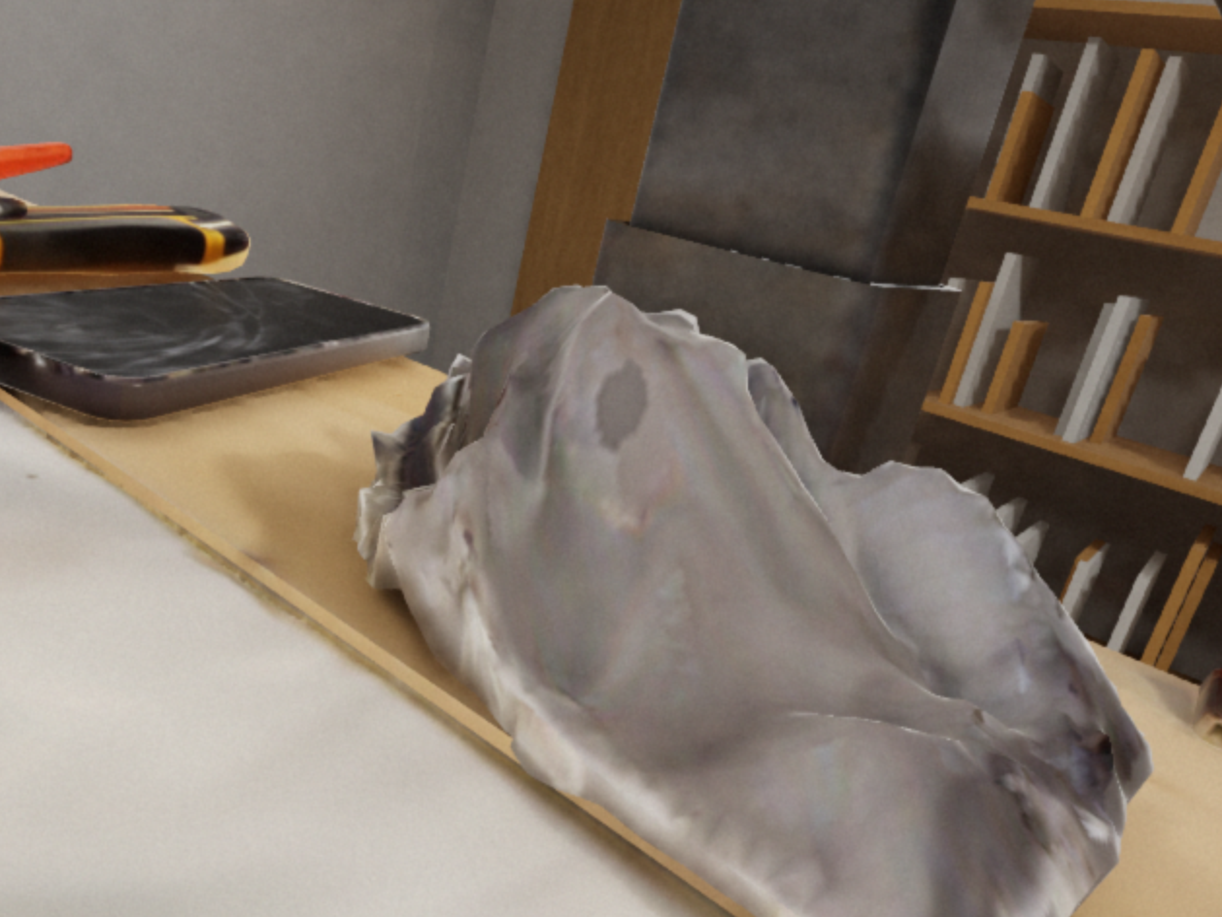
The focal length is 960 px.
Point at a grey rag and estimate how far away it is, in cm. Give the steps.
Location: (645, 473)
Endpoints: (435, 387), (1091, 893)
Apparent size = sqrt((1091 - 435)^2 + (893 - 387)^2) = 828 px
Actual size ≈ 13.3 cm
Distance = focal length * actual size / apparent size = 960 * 13.3 / 828 = 15.4 cm
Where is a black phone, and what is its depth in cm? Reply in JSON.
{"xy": [304, 337], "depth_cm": 30.1}
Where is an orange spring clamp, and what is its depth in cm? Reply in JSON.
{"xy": [8, 158], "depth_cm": 62.9}
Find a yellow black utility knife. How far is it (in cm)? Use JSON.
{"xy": [206, 237], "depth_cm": 41.0}
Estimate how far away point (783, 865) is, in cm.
11.3
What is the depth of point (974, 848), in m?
0.108
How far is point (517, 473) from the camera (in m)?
0.162
